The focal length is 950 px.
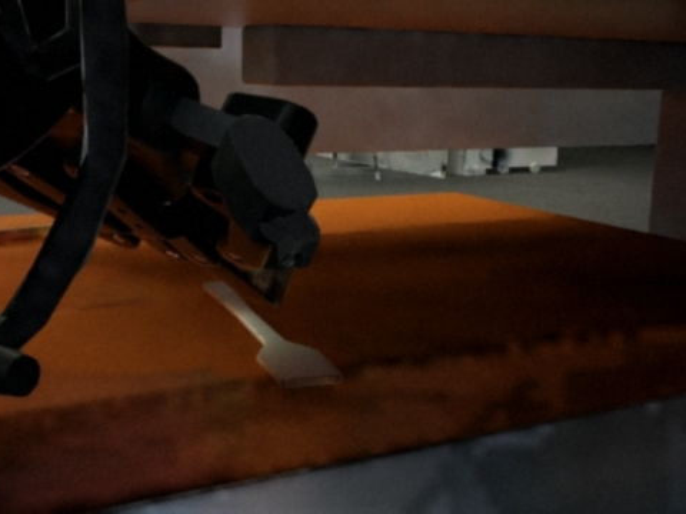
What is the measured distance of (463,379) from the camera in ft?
1.221

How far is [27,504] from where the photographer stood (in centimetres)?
29.2

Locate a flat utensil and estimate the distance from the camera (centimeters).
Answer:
[287,356], 34.1 centimeters

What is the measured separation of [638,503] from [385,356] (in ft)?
0.535

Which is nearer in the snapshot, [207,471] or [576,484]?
[207,471]

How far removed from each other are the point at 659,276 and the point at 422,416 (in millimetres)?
208

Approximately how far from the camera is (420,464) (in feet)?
1.212

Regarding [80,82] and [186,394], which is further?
[186,394]

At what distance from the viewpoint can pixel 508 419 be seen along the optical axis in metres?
0.388

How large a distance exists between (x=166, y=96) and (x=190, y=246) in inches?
2.47

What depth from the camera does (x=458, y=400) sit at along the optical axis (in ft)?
1.223

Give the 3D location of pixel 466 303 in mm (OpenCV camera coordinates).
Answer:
(57, 21, 440)

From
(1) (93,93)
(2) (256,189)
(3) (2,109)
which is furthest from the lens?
(3) (2,109)

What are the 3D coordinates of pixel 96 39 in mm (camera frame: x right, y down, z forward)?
(-28, -25, 108)

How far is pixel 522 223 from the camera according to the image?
2.213 ft

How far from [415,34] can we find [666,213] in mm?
272

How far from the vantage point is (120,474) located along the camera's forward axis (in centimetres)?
30.6

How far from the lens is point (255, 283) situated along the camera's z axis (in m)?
0.307
